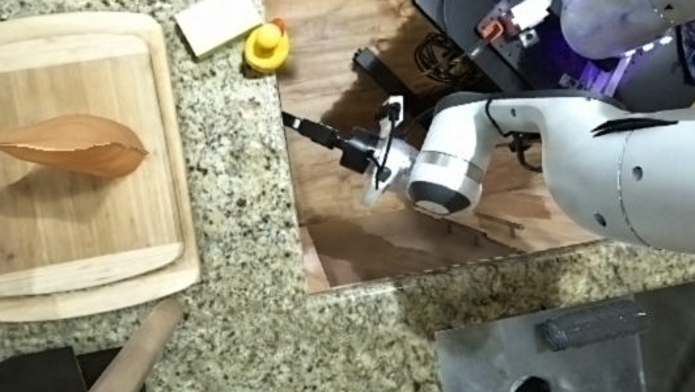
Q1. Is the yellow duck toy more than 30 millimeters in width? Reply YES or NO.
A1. YES

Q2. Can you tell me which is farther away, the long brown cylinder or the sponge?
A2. the sponge

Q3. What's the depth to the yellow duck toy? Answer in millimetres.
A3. 529 millimeters

